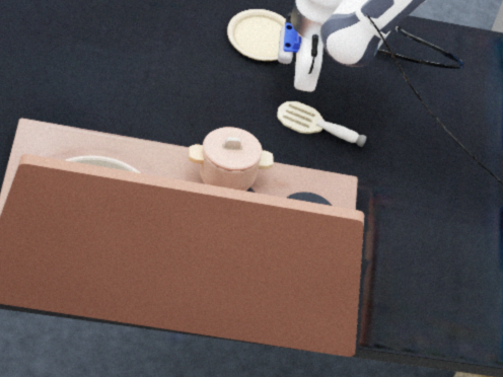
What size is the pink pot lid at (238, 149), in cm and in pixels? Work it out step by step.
Real span ≈ 9.8 cm
Edge pixels: (202, 149), (261, 149)
Span in the image = 261 − 202 = 59 px
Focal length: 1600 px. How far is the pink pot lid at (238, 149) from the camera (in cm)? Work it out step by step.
Distance = focal length × real span ÷ span in the image = 1600 × 9.8 ÷ 59 = 265.8 cm
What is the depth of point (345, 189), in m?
2.79
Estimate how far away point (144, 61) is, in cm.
290.4
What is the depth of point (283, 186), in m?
2.76
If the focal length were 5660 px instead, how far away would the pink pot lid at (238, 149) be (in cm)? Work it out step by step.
Distance = focal length × real span ÷ span in the image = 5660 × 9.8 ÷ 59 = 940.1 cm
